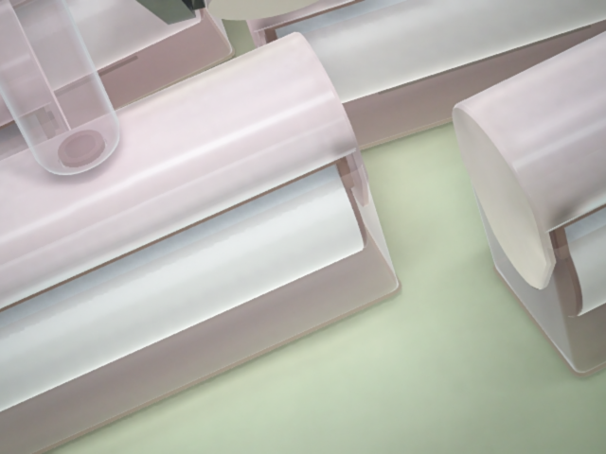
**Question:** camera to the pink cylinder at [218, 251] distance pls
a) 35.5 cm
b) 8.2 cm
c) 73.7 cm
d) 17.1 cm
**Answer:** a) 35.5 cm

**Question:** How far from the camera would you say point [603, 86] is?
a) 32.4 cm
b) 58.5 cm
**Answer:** a) 32.4 cm

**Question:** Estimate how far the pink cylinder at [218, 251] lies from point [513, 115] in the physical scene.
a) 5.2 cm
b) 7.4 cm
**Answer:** b) 7.4 cm

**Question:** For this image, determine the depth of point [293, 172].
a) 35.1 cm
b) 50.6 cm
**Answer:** a) 35.1 cm

